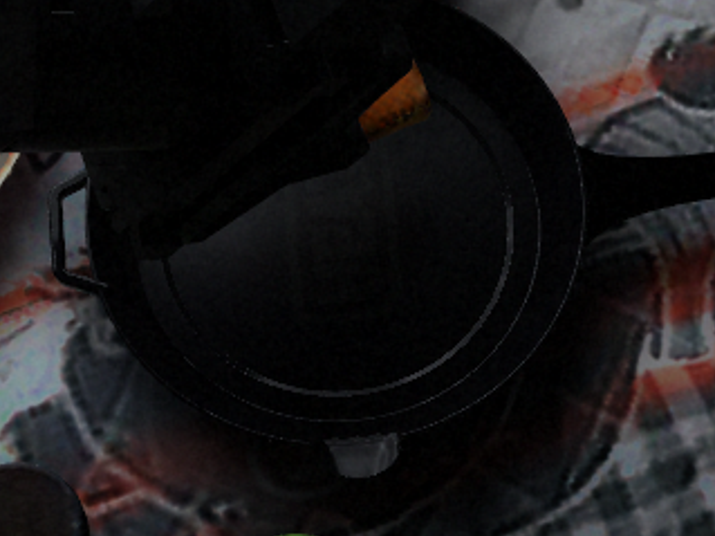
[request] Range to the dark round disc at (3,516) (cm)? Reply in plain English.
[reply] Measured from the camera, the dark round disc at (3,516) is 81.2cm away.
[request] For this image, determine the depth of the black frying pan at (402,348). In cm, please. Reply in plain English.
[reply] Looking through the camera, the black frying pan at (402,348) is about 83.0cm away.
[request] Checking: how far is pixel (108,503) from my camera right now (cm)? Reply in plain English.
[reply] The scene depth at pixel (108,503) is 82.1cm.
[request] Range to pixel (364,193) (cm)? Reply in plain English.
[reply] Pixel (364,193) appears at a camera distance of 84.8cm.
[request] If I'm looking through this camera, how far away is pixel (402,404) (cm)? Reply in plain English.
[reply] The distance between the camera and pixel (402,404) comes out to 82.2cm.
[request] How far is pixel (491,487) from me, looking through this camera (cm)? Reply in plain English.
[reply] As far as I can tell, pixel (491,487) is 82.0cm from the camera.
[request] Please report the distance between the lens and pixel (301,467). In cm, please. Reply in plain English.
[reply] The distance between the camera and pixel (301,467) comes out to 82.4cm.
